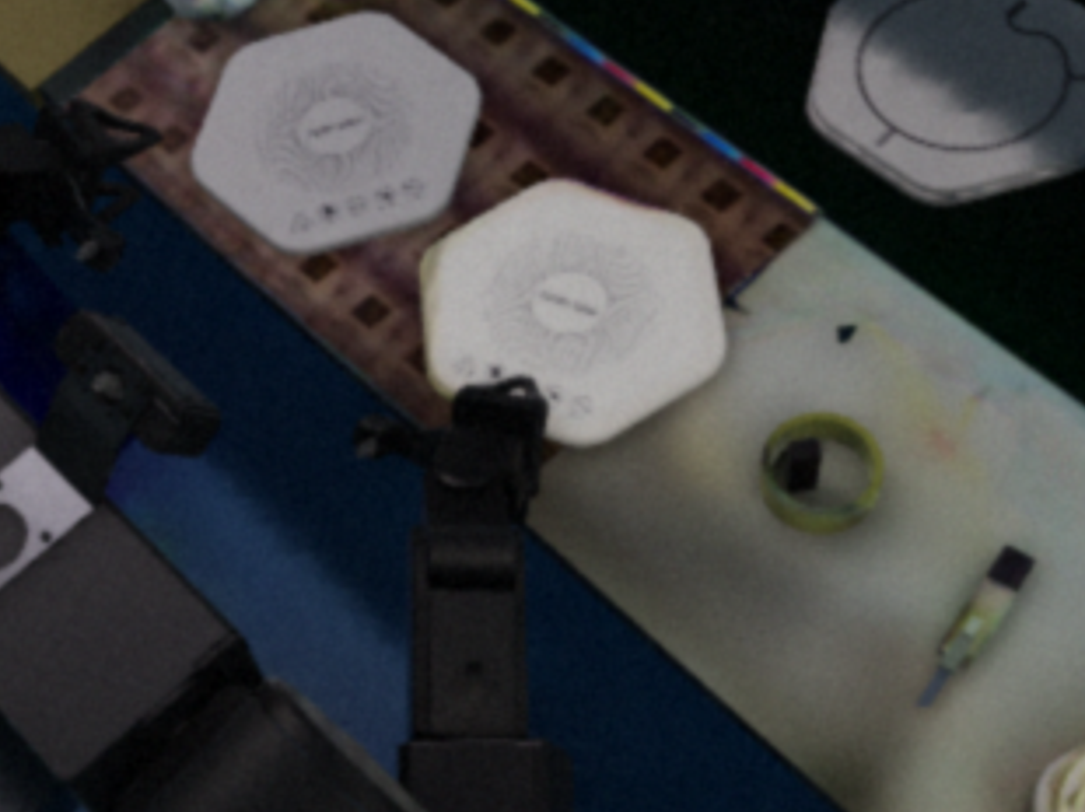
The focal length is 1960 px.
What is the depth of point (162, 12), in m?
1.84
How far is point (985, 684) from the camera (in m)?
1.42
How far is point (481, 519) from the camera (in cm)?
135.0
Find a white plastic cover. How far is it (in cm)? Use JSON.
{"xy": [568, 257], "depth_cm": 162.4}
